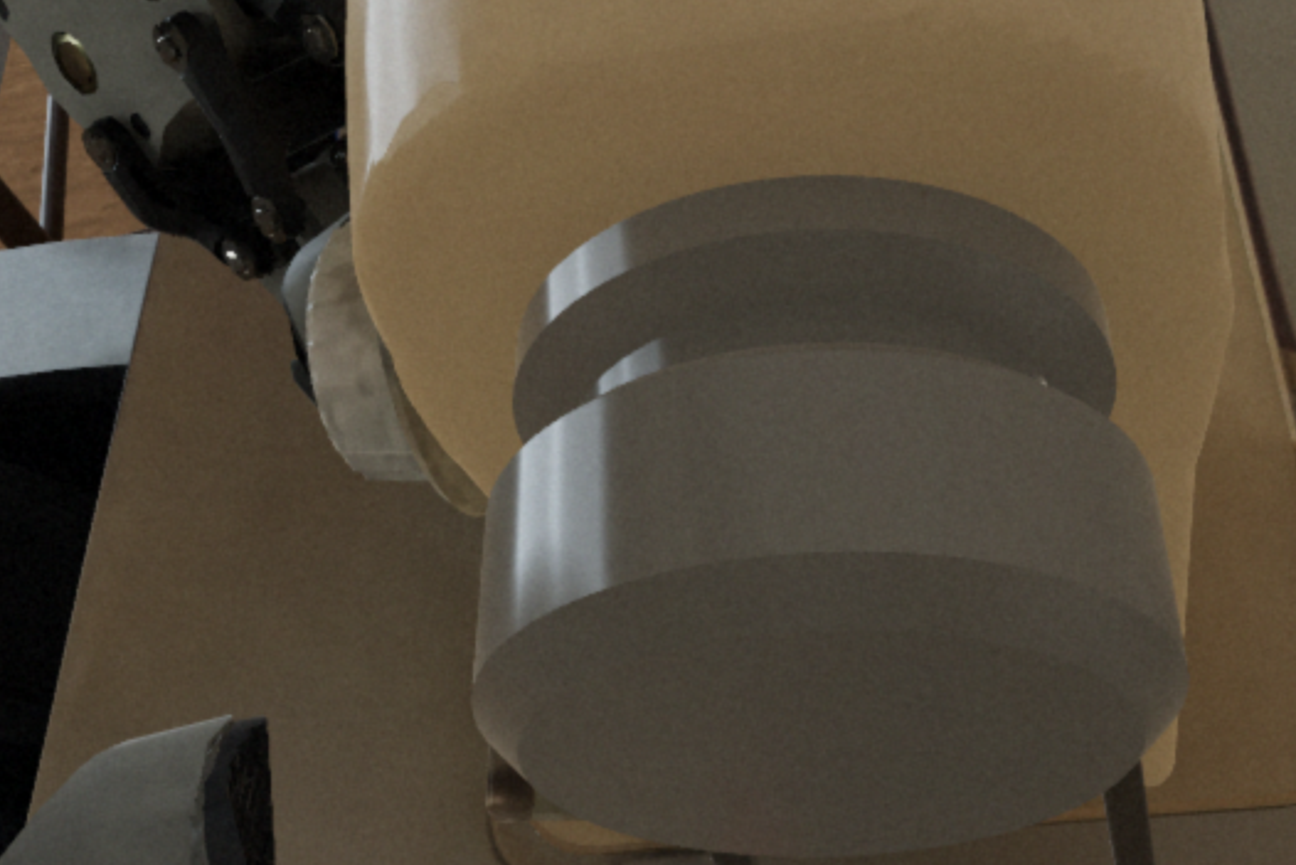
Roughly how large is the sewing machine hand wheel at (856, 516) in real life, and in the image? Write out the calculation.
True size ≈ 6.7 cm
Endpoints: (486, 516), (1160, 516)
Size in pixels = 1160 - 486 = 674 px
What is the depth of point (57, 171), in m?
1.311
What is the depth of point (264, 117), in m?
0.279
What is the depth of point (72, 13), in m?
0.302
